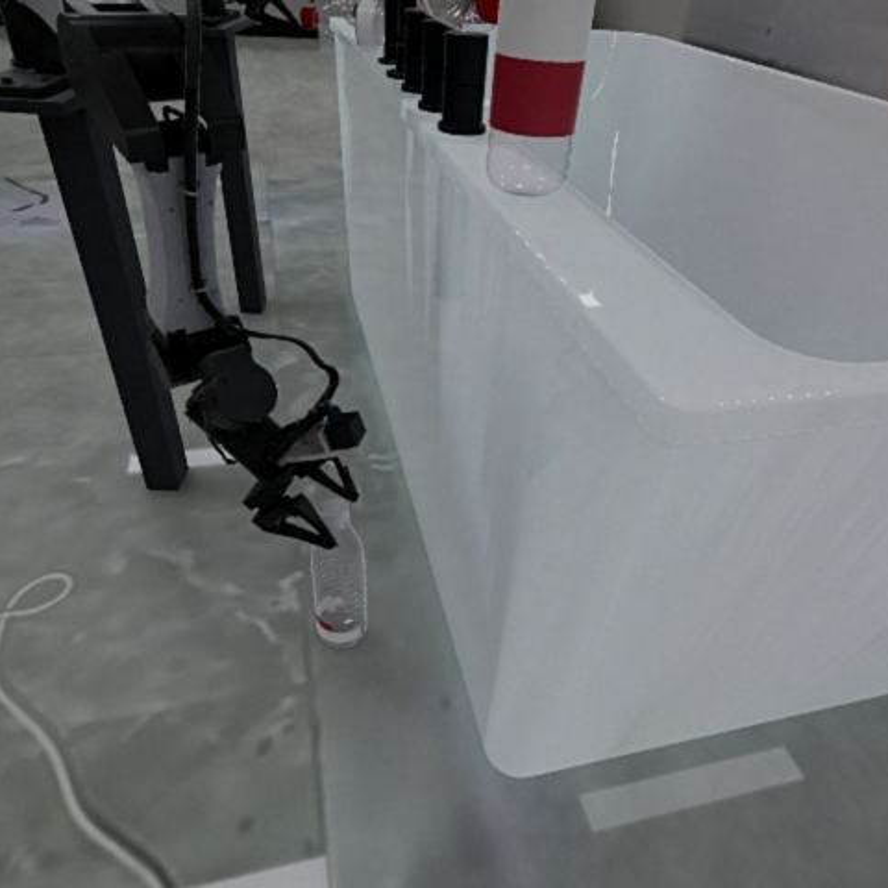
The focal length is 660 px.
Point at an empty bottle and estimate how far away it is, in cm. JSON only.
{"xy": [544, 104], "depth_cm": 45.8}
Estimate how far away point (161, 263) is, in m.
0.58
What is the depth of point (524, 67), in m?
0.45
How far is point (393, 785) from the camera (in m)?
0.71
